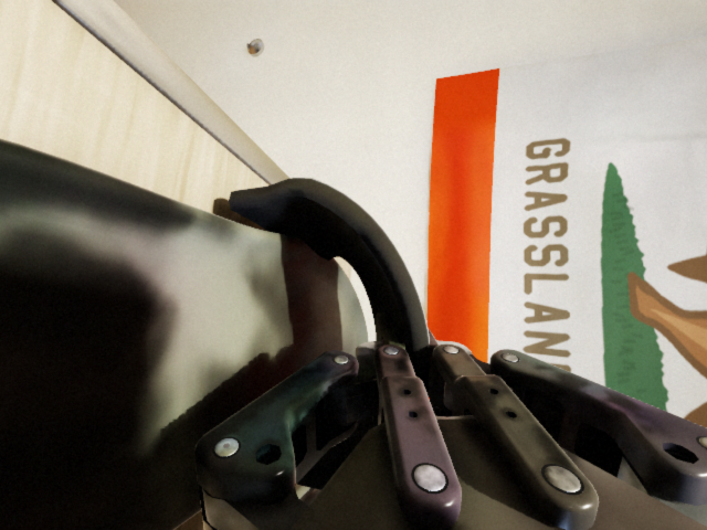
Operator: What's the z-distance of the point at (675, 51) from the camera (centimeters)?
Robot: Roughly 69 cm
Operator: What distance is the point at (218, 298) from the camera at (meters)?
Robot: Roughly 0.12 m
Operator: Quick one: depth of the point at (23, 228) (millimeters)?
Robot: Roughly 61 mm
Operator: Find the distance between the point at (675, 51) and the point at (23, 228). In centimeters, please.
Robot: Roughly 101 cm
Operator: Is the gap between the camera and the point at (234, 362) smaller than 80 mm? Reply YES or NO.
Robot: NO
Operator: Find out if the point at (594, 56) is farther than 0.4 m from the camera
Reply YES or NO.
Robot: YES
